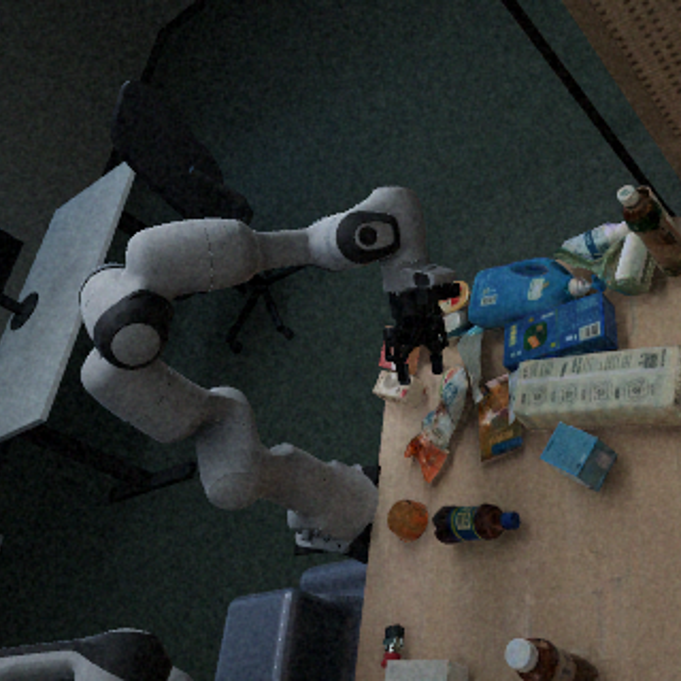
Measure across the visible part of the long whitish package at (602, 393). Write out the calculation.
Actual size: about 12.3 cm
Edge pixels: (601, 353), (604, 427)
Size in pixels = sqrt((604 - 601)^2 + (427 - 353)^2) = 74 px
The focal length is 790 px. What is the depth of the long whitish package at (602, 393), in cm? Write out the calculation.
Distance from the camera = focal length * actual size / size in pixels = 790 * 12.3 / 74 = 131.3 cm
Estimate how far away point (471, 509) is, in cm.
135.2
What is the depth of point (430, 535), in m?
1.456
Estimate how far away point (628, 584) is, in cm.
117.5
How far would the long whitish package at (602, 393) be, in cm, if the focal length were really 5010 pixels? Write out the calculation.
Distance from the camera = focal length * actual size / size in pixels = 5010 * 12.3 / 74 = 832.7 cm
